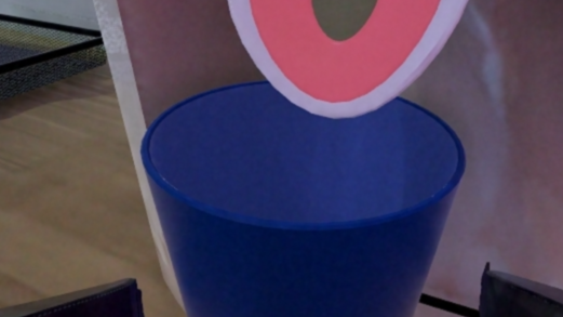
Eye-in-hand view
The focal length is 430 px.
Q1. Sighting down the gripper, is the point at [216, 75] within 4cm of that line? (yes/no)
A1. No.

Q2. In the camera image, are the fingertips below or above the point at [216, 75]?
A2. Below.

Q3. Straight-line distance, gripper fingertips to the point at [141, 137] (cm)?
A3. 8.0cm.

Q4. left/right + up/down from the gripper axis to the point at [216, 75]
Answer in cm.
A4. 3.3cm left, 5.2cm up.

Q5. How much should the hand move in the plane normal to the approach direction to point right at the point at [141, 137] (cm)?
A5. 5.8cm left, 3.2cm up.

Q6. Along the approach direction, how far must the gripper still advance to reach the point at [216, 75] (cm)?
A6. 4.9cm.

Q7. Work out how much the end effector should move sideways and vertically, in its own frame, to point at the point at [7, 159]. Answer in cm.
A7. 21.3cm left, 1.3cm down.

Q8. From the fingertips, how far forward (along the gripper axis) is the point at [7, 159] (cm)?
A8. 18.4cm.

